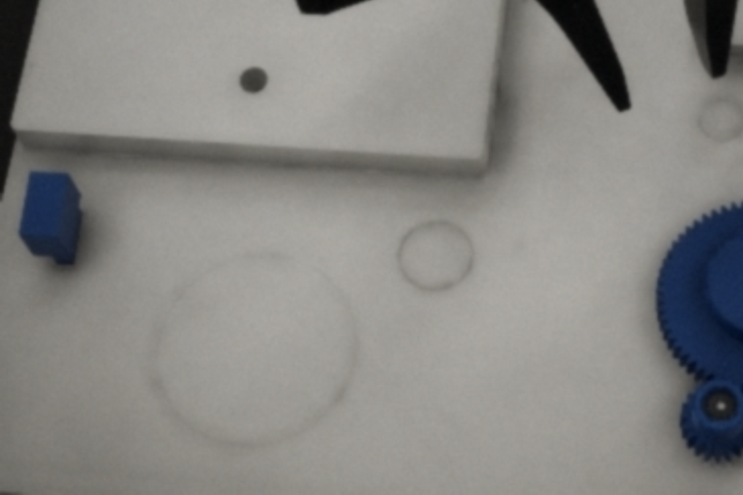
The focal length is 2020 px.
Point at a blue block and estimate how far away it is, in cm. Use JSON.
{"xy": [49, 194], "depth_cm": 61.2}
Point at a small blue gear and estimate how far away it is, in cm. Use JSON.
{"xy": [725, 447], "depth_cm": 58.1}
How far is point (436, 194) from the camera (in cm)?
63.3
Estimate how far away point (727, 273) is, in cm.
59.3
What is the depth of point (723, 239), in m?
0.610
